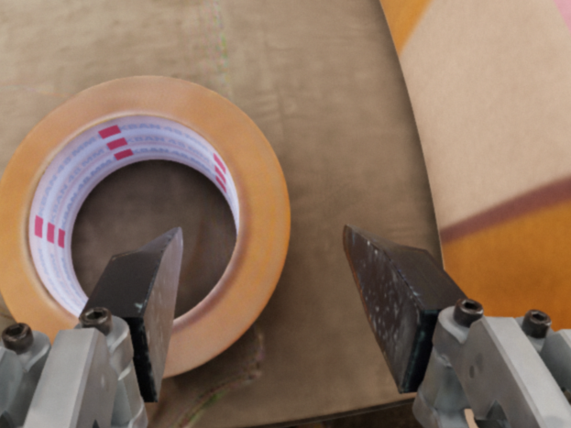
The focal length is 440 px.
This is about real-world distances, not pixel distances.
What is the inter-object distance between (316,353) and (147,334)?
118mm

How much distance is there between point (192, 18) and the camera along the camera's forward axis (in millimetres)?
207

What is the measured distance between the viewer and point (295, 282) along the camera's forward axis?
182 mm

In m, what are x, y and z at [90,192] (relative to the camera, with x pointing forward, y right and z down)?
(0.181, -0.086, -0.012)

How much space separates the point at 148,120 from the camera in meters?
0.15

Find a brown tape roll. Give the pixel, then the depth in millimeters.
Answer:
(251, 184), 143 millimeters

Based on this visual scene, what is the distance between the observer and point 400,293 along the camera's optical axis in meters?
0.09

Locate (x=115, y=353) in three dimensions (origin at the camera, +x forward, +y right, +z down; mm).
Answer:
(59, -25, 21)

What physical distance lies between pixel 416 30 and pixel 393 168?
2.55 inches

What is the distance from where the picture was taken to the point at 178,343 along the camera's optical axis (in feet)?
0.42

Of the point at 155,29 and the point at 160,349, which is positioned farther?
the point at 155,29

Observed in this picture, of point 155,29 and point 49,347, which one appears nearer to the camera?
point 49,347

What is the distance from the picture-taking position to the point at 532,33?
10.6 cm

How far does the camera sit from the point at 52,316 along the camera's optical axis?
126 mm

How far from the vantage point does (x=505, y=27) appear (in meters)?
0.12

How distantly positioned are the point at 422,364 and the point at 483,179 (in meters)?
0.09

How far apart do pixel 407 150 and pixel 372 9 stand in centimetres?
8.5

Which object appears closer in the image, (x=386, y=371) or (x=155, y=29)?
(x=386, y=371)
